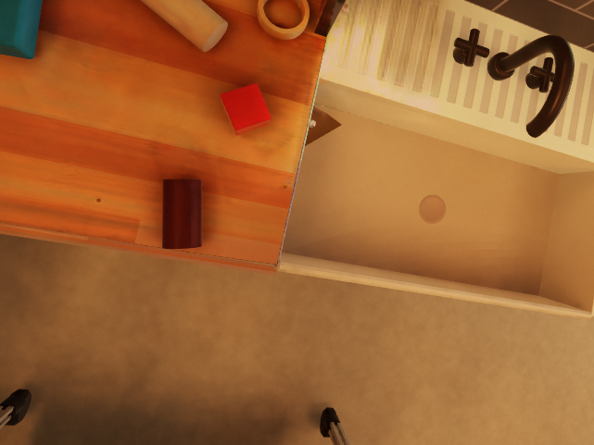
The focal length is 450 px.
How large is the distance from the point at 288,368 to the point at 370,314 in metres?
0.194

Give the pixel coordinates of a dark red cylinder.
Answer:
(181,214)

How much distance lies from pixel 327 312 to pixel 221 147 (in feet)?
2.074

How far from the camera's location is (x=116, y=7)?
36.8 centimetres

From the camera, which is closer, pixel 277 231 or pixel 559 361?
pixel 277 231

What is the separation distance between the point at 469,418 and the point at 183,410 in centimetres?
60.8

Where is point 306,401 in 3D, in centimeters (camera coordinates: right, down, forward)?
(3.0, 36.2, 95.4)

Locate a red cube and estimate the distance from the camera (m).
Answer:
(248, 98), 0.351 m

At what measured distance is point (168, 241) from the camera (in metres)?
0.356

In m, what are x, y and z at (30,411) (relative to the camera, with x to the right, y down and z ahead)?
(-0.428, 0.314, 0.900)

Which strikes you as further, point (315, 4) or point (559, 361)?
point (559, 361)

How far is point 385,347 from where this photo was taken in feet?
3.176

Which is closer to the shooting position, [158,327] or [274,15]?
[274,15]

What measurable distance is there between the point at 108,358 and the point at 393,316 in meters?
0.534

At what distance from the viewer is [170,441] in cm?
92.8

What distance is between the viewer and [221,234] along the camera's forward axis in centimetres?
38.5

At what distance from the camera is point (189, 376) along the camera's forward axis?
0.926m

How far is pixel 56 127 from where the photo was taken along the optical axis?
0.369 metres

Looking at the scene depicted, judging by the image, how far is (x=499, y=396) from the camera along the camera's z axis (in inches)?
39.63
